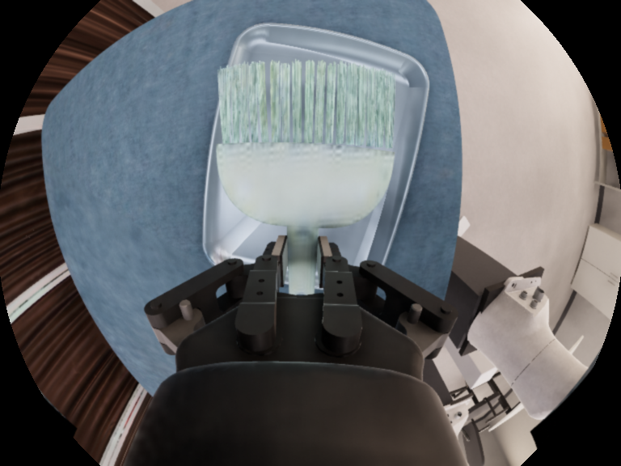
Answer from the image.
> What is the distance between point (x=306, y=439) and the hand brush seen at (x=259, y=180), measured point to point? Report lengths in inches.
5.4 inches
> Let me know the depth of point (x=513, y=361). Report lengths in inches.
7.2 inches
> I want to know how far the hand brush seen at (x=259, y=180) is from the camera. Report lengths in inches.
5.4 inches
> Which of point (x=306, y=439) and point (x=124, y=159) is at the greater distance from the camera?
point (x=124, y=159)
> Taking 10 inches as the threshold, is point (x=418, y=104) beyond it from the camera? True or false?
false
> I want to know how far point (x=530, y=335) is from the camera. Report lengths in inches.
7.0 inches
